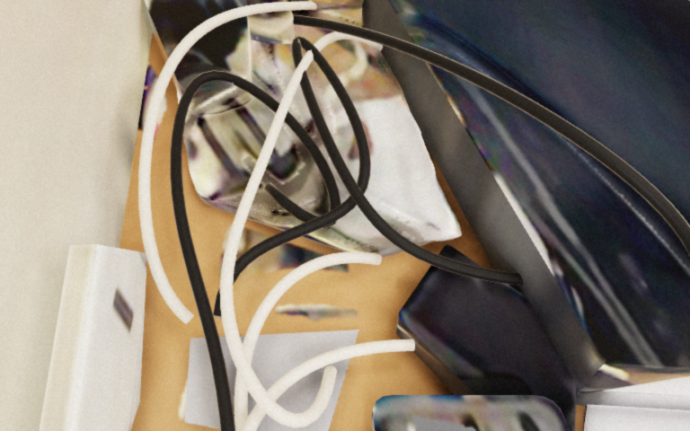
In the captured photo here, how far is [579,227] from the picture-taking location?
11.91 inches

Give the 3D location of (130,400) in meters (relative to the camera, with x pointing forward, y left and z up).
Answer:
(0.292, 0.099, -0.085)

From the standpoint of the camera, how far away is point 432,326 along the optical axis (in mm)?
309

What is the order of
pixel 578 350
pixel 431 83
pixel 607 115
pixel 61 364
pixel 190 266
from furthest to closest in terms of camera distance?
pixel 431 83
pixel 607 115
pixel 190 266
pixel 578 350
pixel 61 364

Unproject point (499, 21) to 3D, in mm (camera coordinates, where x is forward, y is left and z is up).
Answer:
(389, -94, 119)

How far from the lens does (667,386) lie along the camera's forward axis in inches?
11.08

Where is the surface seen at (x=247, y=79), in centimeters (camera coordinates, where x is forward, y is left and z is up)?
(39.5, 6.1, 8.5)

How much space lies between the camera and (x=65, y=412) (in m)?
0.222

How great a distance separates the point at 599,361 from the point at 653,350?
2.3 centimetres

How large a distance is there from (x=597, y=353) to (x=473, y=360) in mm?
56

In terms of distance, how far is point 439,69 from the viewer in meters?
0.364

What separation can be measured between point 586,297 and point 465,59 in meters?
0.159

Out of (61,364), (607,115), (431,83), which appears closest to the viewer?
(61,364)

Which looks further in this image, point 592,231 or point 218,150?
point 218,150

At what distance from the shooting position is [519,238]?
310mm

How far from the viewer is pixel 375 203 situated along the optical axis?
0.362 metres

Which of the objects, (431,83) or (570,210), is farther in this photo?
(431,83)

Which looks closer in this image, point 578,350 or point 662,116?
point 578,350

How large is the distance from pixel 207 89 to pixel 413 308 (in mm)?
186

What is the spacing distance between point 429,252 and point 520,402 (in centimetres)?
8.6

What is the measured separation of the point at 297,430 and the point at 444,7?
26.5 centimetres

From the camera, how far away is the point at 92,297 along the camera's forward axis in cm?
24.9

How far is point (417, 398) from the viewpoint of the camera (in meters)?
0.271
